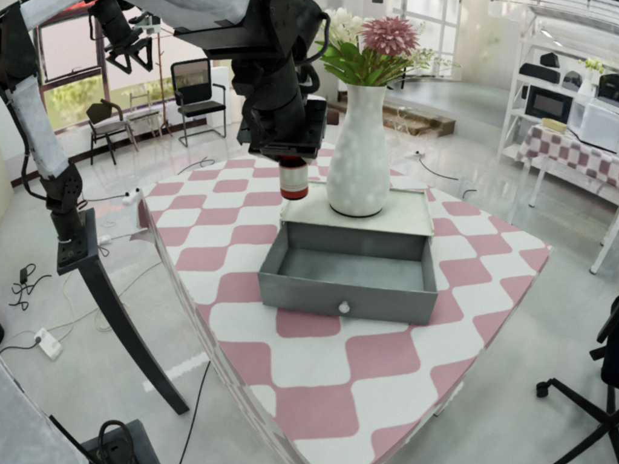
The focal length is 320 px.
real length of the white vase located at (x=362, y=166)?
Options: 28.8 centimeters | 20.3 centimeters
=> 20.3 centimeters
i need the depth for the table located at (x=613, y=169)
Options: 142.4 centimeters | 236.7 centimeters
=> 142.4 centimeters
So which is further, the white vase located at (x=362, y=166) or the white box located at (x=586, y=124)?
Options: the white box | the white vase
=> the white box
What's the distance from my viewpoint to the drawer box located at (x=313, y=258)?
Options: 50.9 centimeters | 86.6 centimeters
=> 50.9 centimeters
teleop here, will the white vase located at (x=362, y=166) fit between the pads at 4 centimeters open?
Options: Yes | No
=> No
